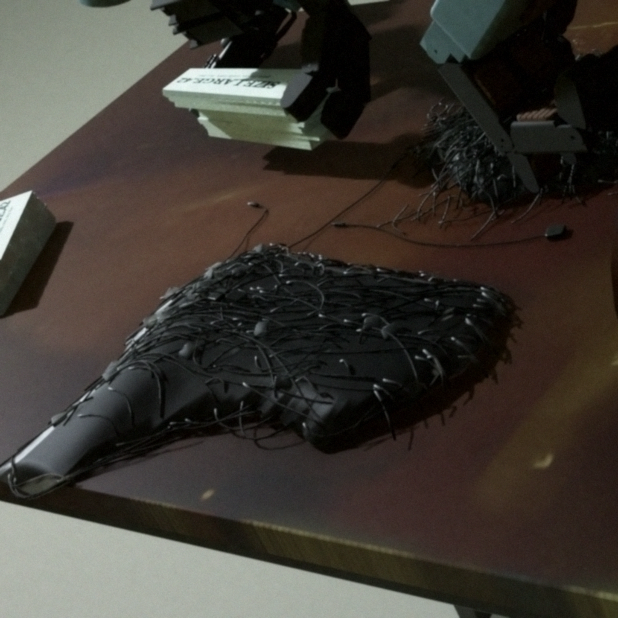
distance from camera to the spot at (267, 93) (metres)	1.015
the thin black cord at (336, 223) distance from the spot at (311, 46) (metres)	0.118
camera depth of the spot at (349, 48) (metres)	1.015
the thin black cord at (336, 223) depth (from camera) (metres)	0.971
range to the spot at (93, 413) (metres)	0.876
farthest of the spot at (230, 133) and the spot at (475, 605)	spot at (230, 133)
